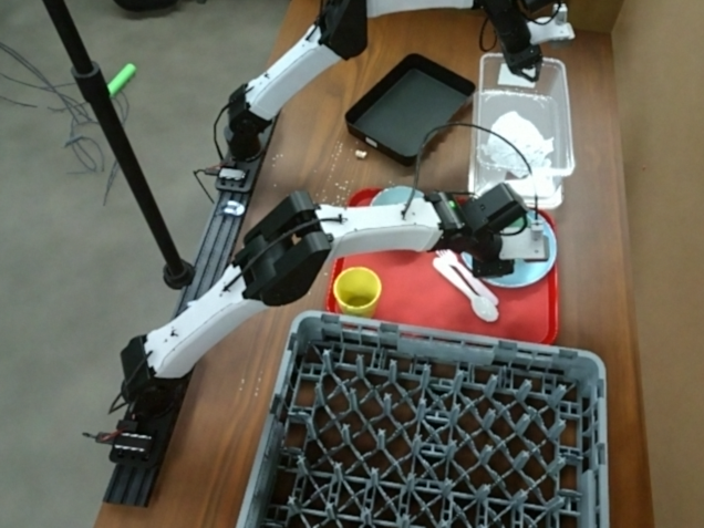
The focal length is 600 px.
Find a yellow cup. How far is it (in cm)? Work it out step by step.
Location: (356, 288)
Opposite edges: (334, 288), (378, 295)
Size in the image = √((378 − 334)² + (295 − 288)²) = 45 px
Physical size ≈ 7.9 cm
Depth = focal length × physical size ÷ size in the image = 600 × 7.9 ÷ 45 = 105.3 cm
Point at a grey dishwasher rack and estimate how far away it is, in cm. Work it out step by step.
Location: (597, 506)
Opposite edges: (265, 419), (606, 419)
Size in the image = 606 − 265 = 341 px
Physical size ≈ 51.6 cm
Depth = focal length × physical size ÷ size in the image = 600 × 51.6 ÷ 341 = 90.8 cm
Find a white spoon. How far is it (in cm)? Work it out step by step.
Location: (480, 307)
Opposite edges: (435, 259), (495, 319)
Size in the image = √((495 − 435)² + (319 − 259)²) = 85 px
Physical size ≈ 16.0 cm
Depth = focal length × physical size ÷ size in the image = 600 × 16.0 ÷ 85 = 112.9 cm
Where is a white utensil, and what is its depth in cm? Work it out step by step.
Location: (473, 281)
Opposite edges: (445, 254), (496, 305)
Size in the image = √((496 − 445)² + (305 − 254)²) = 72 px
Physical size ≈ 13.7 cm
Depth = focal length × physical size ÷ size in the image = 600 × 13.7 ÷ 72 = 114.2 cm
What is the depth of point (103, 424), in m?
1.666
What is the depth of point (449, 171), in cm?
126.1
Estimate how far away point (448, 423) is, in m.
0.950
